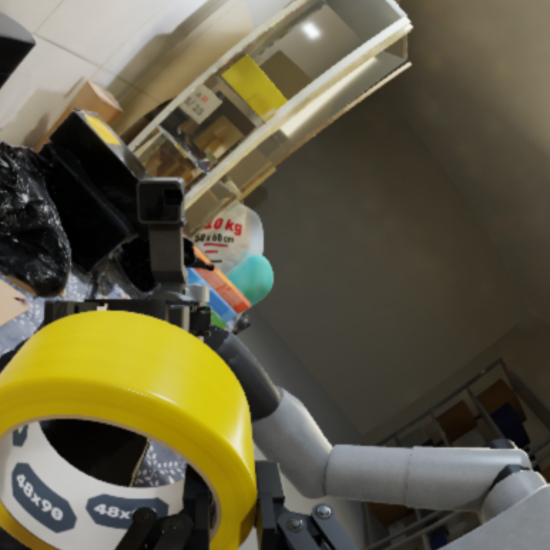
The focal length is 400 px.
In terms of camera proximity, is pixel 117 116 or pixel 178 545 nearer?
pixel 178 545

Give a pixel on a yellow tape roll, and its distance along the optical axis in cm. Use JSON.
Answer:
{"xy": [190, 399], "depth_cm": 10.1}

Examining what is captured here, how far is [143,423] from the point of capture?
3.70 inches

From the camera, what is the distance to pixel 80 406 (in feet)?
0.296

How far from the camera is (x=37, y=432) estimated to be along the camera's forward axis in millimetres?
137

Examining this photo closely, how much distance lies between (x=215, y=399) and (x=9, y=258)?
58.1 cm

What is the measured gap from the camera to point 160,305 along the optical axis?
0.266 meters

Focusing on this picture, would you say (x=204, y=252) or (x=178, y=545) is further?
(x=204, y=252)

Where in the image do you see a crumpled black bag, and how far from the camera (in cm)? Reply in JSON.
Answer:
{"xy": [24, 210], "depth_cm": 56.9}

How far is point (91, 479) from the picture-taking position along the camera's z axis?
0.152 meters

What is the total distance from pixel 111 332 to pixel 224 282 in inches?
35.70

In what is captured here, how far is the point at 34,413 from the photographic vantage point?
0.089 meters

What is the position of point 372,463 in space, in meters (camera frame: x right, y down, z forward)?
(0.145, 0.256, 0.498)

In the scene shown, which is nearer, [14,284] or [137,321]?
[137,321]

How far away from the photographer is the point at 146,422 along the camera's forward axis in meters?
0.094

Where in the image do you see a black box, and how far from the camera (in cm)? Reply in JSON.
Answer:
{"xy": [110, 174], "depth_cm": 68.8}

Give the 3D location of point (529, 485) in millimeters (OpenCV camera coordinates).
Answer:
(319, 226, 361)

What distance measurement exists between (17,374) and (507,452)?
1.836ft

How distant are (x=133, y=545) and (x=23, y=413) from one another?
49mm

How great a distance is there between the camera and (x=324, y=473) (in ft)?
1.717
